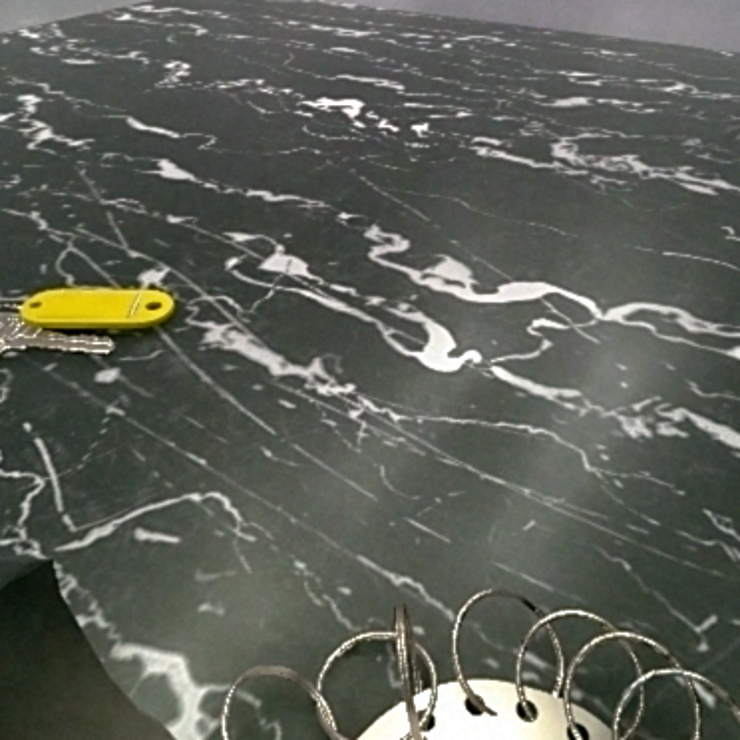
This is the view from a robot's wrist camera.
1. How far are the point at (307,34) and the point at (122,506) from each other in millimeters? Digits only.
486
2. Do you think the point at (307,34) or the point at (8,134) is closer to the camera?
point at (8,134)
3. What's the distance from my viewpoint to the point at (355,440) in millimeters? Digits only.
197
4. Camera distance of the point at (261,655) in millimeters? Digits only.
151
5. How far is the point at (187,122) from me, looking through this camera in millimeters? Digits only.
391
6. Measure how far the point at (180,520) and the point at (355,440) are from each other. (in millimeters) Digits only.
49
